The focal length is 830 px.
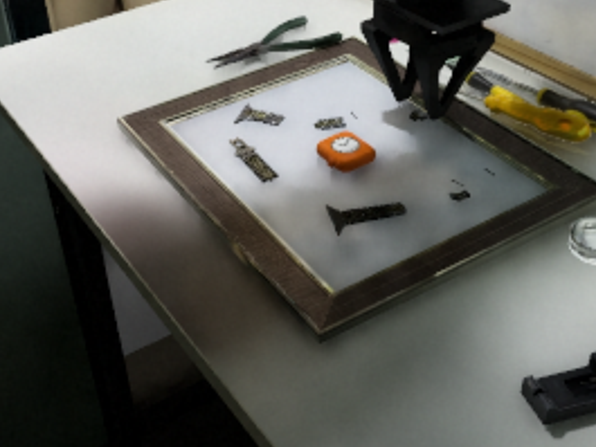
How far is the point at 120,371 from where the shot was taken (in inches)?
42.83

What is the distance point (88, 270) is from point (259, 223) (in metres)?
0.441

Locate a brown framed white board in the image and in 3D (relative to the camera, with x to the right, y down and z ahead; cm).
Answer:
(437,252), at (9.2, 1.9, 56.3)

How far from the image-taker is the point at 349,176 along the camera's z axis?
25.21 inches

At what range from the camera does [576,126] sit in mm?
663

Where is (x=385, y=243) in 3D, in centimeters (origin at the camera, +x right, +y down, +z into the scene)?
(6.0, 1.4, 57.9)

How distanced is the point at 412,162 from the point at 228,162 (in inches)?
5.69

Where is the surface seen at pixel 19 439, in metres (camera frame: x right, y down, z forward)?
(-0.421, 0.326, 1.223)

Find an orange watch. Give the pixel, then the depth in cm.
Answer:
[338, 153], 64.3 cm

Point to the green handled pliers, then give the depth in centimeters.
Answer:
(262, 48), 79.6 centimeters

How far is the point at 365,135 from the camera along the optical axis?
0.683m

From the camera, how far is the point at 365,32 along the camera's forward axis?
0.667 metres

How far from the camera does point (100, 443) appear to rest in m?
1.336

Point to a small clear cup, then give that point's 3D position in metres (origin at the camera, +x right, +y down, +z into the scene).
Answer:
[583,232], at (0.195, 0.006, 0.588)

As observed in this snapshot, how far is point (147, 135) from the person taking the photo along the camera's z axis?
68.2cm

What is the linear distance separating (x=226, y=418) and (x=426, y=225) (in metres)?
0.882

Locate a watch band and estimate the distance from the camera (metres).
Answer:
(390, 212), 0.601 metres

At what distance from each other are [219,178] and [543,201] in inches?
9.30

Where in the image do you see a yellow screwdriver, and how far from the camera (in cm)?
(579, 126), 66.3 cm

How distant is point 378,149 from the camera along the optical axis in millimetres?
668
